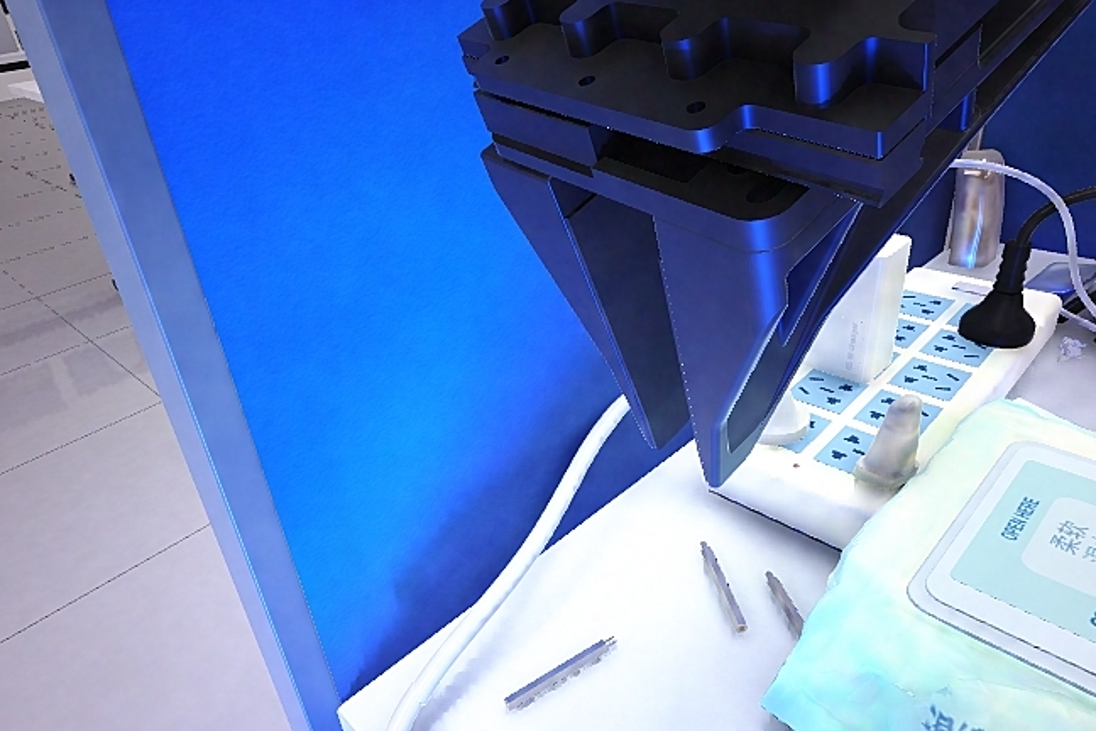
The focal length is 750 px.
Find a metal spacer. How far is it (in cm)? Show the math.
Pixel: (515, 698)
Opposite edges: (506, 705), (615, 638)
Apparent size = √((615 - 506)² + (705 - 638)²) = 128 px
True size ≈ 5.1 cm
Depth = focal length · true size / apparent size = 750 · 5.1 / 128 = 29.9 cm
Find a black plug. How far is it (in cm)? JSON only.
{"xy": [981, 320], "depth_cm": 41.7}
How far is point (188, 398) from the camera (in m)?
0.213
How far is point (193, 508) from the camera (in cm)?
160.9
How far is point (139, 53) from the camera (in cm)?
17.9
